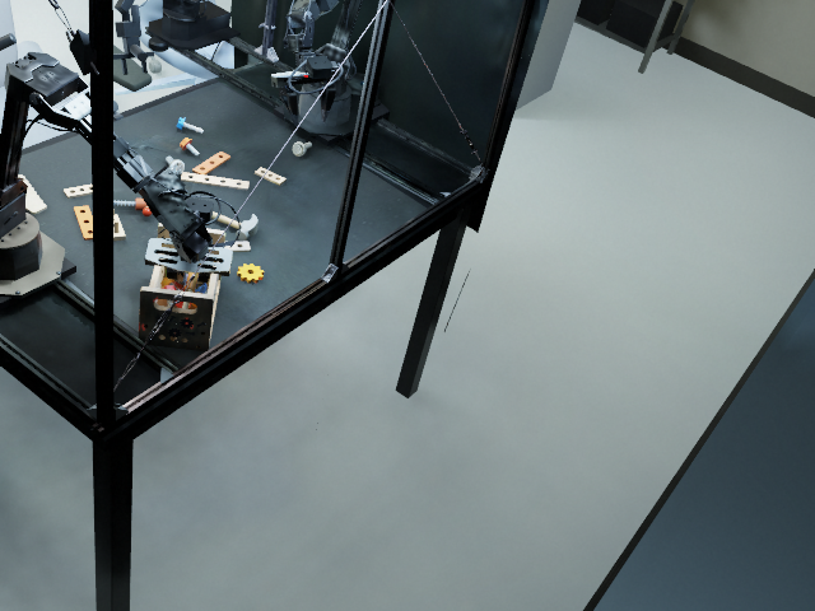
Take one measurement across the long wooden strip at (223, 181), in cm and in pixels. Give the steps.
True span: about 15.2 cm
Opposite edges: (181, 176), (248, 185)
Apparent span = sqrt((248 - 181)^2 + (185 - 176)^2) = 68 px
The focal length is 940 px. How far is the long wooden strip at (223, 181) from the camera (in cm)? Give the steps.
Distance = focal length * true span / apparent span = 940 * 15.2 / 68 = 210.1 cm
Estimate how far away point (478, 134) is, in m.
2.332
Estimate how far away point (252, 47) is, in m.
2.639
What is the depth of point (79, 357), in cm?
166.3
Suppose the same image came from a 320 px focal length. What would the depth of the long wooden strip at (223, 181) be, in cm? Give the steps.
Distance = focal length * true span / apparent span = 320 * 15.2 / 68 = 71.5 cm
